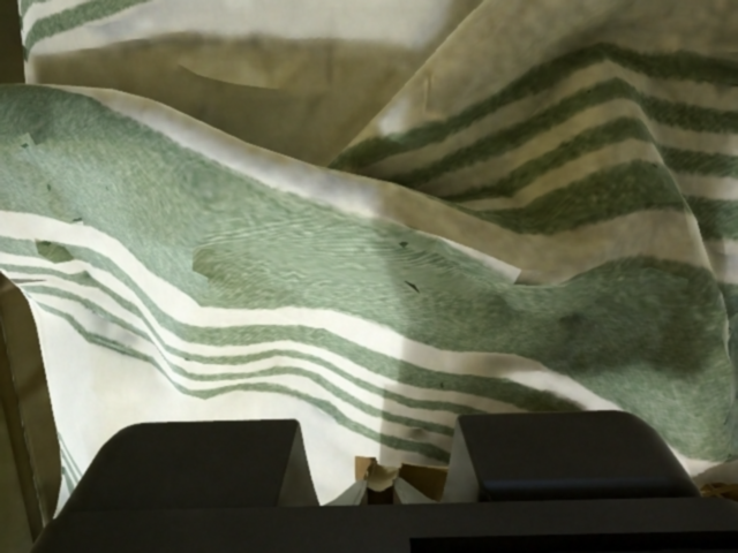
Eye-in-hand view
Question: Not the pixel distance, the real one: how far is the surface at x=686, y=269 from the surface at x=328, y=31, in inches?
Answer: 4.7 inches

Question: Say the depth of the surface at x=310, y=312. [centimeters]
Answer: 16.2 centimeters

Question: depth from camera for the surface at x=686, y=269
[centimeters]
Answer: 11.7 centimeters

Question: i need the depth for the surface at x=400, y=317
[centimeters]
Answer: 15.1 centimeters

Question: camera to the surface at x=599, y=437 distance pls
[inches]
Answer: 1.9 inches

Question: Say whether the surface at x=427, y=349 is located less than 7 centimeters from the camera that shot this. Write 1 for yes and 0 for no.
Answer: 0

